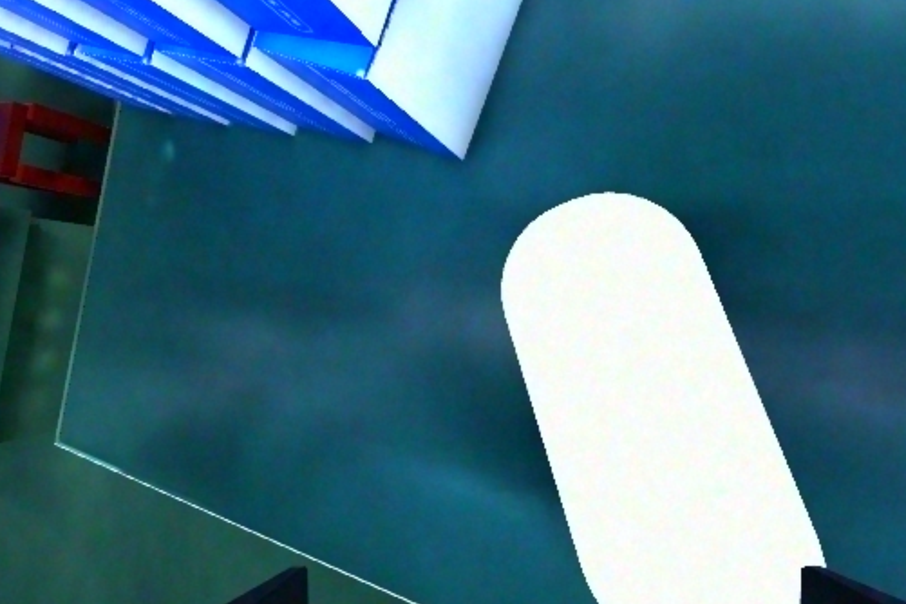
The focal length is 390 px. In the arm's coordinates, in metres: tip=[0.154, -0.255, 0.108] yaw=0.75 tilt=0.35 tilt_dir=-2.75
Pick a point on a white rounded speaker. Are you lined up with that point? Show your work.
White rounded speaker: pixel (594, 302)
Going straight down, the gripper lands at: (597, 447)
Offset right in the image ≈ 0.000 m
Offset up in the image ≈ 0.054 m
Image right, in the arm's axes = (cos(yaw), sin(yaw)) = (cos(0.75), sin(0.75)) = (0.732, 0.682)
Image up, in the arm's axes = (-sin(yaw), cos(yaw)) = (-0.682, 0.732)
Move = offset right × image right + offset up × image up = 0.000 × (0.732, 0.682) + 0.054 × (-0.682, 0.732) = (-0.037, 0.040) m
Goal = tip + move = (0.154, -0.255) + (-0.037, 0.040) = (0.117, -0.215) m
Length of the move = √((-0.037)² + 0.040²) = 0.054 m
Lined up (within 0.02 m)? 0.054 ≥ 0.02, so no
